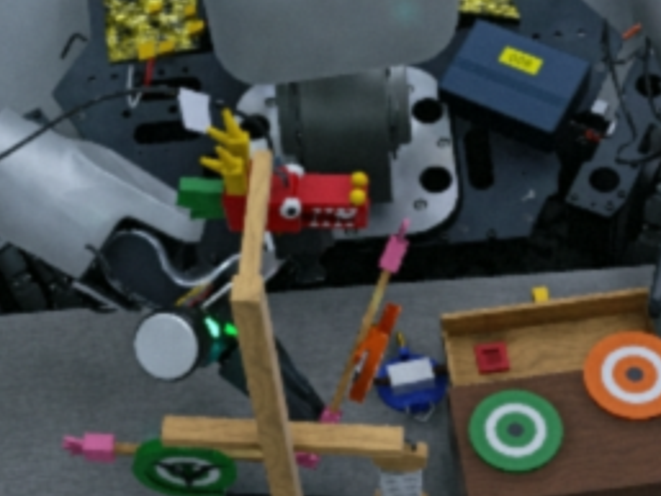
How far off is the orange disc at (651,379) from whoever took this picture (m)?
1.31
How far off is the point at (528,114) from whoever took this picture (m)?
1.74
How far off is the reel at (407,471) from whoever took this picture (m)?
1.19
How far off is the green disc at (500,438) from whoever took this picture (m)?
1.29
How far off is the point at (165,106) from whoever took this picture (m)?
1.81
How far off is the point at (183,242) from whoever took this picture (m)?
1.26
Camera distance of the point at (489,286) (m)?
1.47
